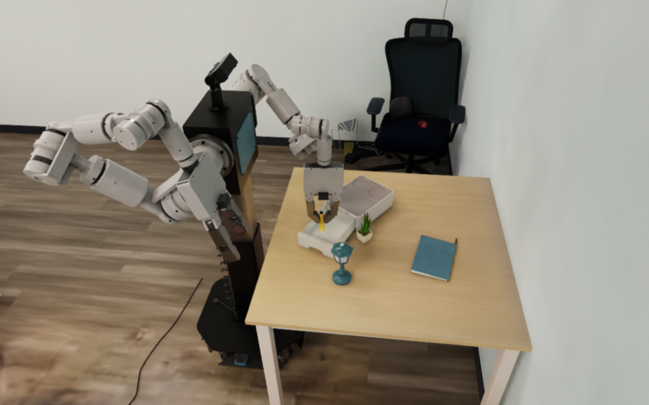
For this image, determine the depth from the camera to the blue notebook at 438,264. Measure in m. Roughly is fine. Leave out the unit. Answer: 1.9
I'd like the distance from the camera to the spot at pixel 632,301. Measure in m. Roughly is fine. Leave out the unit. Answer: 1.0
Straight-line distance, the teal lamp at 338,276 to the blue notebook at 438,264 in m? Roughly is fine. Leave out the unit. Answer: 0.4
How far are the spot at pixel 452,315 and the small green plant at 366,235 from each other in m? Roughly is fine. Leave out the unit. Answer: 0.5
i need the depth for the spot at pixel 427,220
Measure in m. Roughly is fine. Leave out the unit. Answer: 2.1
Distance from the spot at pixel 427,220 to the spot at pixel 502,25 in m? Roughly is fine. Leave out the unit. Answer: 1.0
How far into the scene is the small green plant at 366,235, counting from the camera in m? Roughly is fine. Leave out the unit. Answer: 2.0
